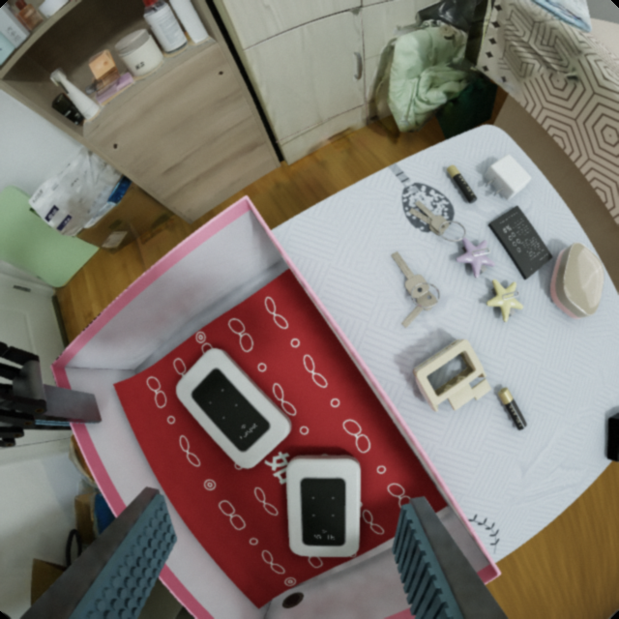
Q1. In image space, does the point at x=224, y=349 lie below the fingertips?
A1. No.

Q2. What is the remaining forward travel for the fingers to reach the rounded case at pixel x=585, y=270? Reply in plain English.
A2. Depth-wise, along the approach, the rounded case at pixel x=585, y=270 lies in front of the fingers by 12.4 centimetres.

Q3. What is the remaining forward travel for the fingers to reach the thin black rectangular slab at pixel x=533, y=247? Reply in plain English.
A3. Looking down the gripper's axis, the fingertips are behind the thin black rectangular slab at pixel x=533, y=247 by 15.9 centimetres.

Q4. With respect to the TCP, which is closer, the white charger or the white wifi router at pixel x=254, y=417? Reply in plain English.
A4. Between the white wifi router at pixel x=254, y=417 and the white charger, the end-of-arm tool is nearest to the white wifi router.

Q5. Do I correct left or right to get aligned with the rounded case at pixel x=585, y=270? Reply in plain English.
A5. Relative to the end effector, the rounded case at pixel x=585, y=270 falls on the right.

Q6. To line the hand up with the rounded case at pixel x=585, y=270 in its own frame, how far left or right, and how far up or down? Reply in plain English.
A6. In the gripper's frame, pointing the fingers straight at the rounded case at pixel x=585, y=270 calls for a shift of 27.4 centimetres right and 9.7 centimetres up.

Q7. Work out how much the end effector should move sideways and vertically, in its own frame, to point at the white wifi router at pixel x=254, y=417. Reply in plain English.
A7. To line the gripper up with the white wifi router at pixel x=254, y=417 in its own frame, it should move 3.3 centimetres left and 2.3 centimetres down.

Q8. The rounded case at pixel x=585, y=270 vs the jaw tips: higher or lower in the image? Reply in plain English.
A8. The rounded case at pixel x=585, y=270 is higher in the image.

